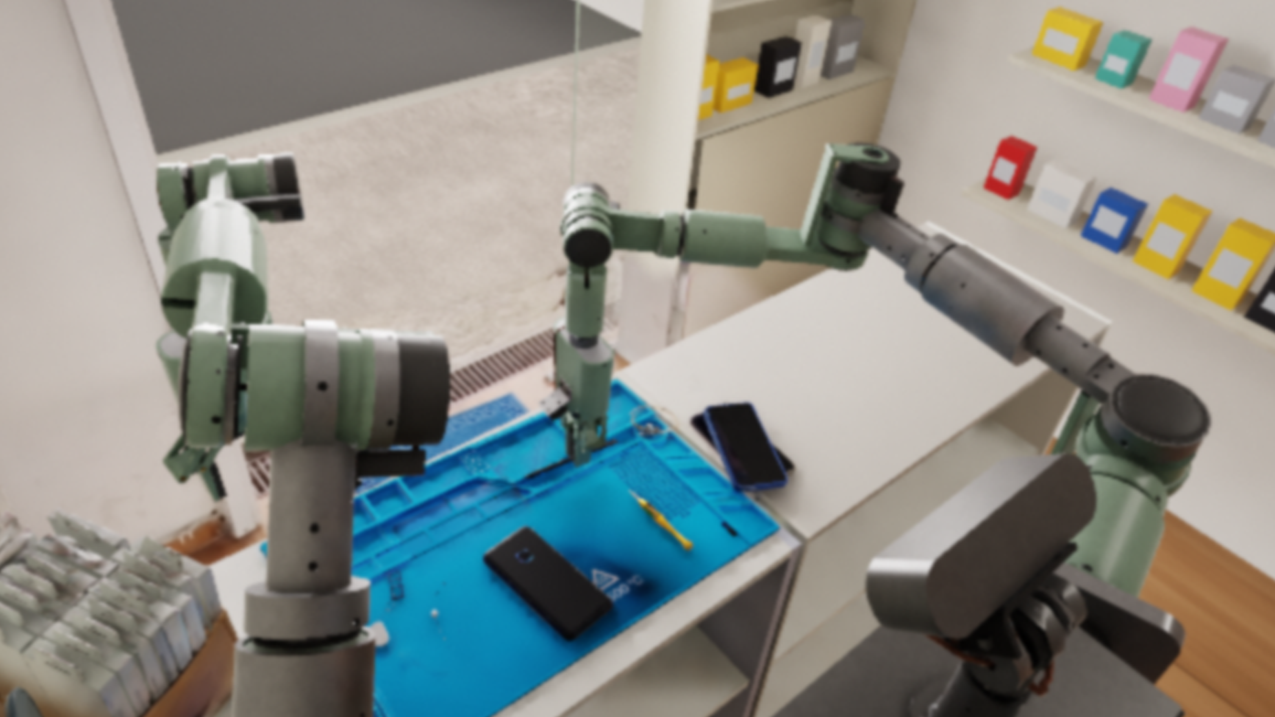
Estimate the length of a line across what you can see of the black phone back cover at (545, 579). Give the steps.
True span ≈ 6.8 cm
Edges: (527, 599), (564, 560)
Span in the image = √((564 − 527)² + (599 − 560)²) = 54 px
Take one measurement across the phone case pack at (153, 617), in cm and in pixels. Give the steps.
True span ≈ 10.9 cm
Edges: (106, 578), (194, 652)
Span in the image = √((194 − 106)² + (652 − 578)²) = 115 px
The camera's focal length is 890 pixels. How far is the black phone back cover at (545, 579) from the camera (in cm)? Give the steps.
Distance = focal length × true span ÷ span in the image = 890 × 6.8 ÷ 54 = 112.1 cm
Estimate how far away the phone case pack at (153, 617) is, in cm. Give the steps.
Distance = focal length × true span ÷ span in the image = 890 × 10.9 ÷ 115 = 84.4 cm
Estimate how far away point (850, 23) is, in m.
2.669
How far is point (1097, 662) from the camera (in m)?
0.611
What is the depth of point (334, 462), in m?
0.487
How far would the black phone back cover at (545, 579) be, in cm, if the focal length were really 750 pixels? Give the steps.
Distance = focal length × true span ÷ span in the image = 750 × 6.8 ÷ 54 = 94.4 cm
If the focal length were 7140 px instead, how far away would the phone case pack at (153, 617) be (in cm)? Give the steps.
Distance = focal length × true span ÷ span in the image = 7140 × 10.9 ÷ 115 = 676.7 cm
